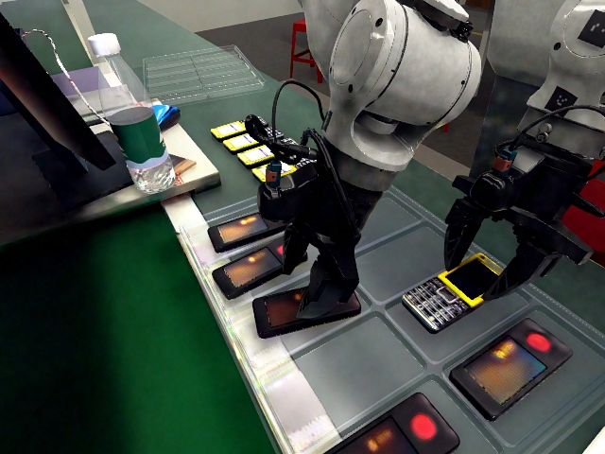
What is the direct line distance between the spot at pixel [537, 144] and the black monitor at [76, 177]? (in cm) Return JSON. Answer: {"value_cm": 70.7}
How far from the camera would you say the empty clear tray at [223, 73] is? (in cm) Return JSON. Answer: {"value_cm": 116.7}
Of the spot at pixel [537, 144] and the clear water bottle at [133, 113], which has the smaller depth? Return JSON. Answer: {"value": "spot at pixel [537, 144]"}
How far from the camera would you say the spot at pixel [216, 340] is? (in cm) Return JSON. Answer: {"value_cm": 44.0}
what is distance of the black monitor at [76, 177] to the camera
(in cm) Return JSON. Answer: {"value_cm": 65.8}
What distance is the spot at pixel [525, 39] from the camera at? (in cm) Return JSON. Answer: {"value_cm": 47.3}
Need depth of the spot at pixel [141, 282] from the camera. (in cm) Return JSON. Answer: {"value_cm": 52.0}
